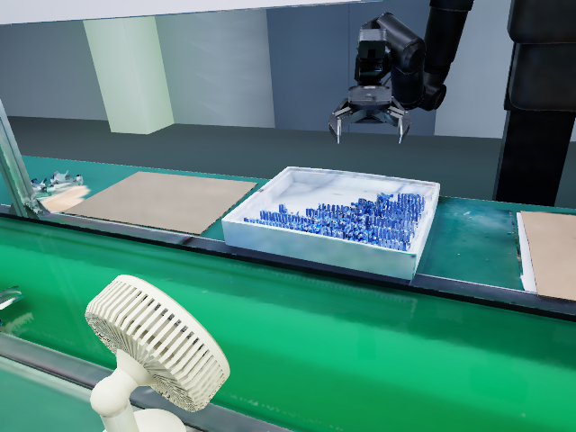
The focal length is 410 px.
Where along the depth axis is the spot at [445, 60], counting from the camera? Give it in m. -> 1.015m.
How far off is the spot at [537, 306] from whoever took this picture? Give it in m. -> 0.642m.
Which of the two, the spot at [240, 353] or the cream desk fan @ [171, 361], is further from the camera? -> The spot at [240, 353].
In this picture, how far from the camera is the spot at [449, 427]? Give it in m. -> 0.484m.
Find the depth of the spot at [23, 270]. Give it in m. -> 0.859m.
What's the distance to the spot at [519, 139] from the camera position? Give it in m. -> 1.118m.
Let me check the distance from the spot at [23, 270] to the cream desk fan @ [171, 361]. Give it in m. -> 0.689m.
